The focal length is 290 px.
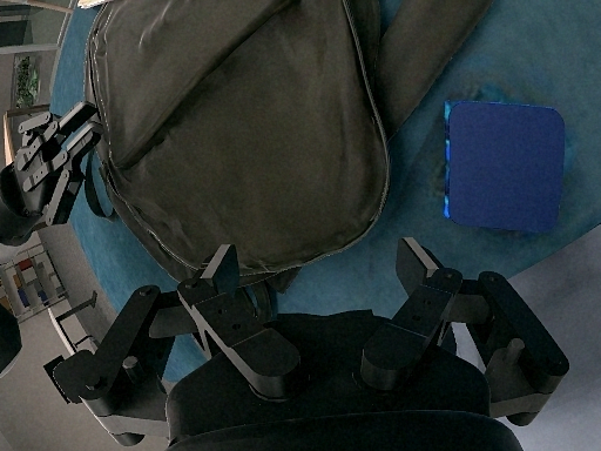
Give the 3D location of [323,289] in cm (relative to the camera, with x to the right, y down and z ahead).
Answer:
(1.9, 5.3, 23.3)

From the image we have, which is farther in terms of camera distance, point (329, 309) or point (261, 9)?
point (329, 309)

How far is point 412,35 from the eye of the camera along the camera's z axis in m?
0.132

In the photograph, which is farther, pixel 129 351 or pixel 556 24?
pixel 556 24

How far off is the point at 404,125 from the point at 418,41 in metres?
0.053

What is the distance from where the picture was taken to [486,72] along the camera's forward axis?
0.126 metres

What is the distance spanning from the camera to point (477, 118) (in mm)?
107

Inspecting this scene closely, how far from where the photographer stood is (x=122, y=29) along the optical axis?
0.694 ft

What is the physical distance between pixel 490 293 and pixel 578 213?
113mm

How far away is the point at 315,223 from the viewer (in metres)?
0.172

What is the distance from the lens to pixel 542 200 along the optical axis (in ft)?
0.333

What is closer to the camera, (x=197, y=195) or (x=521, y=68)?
(x=521, y=68)

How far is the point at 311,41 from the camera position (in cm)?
13.2

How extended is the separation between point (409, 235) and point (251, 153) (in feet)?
0.381

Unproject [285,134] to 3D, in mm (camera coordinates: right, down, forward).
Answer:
(-8, -52, 159)

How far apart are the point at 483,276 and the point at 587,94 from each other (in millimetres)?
136

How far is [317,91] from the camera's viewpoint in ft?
0.463

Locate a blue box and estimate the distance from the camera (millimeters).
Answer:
[519, 156], 102 millimeters
